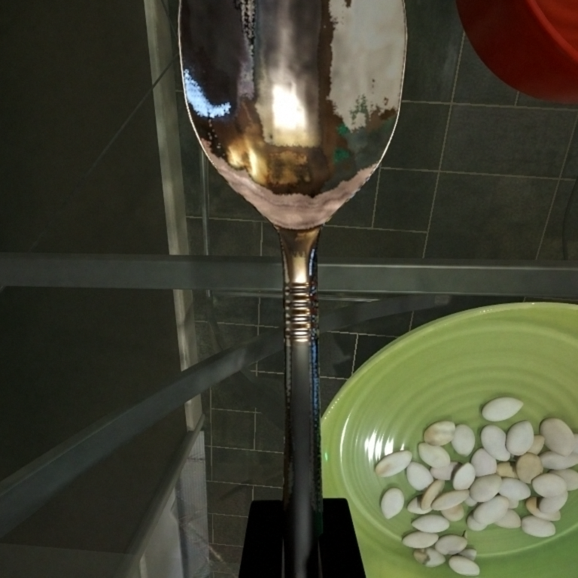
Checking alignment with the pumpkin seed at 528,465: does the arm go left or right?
Right.
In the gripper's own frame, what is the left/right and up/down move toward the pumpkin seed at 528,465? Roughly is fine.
Right: 12 cm and down: 3 cm.
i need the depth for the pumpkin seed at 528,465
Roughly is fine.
~16 cm.
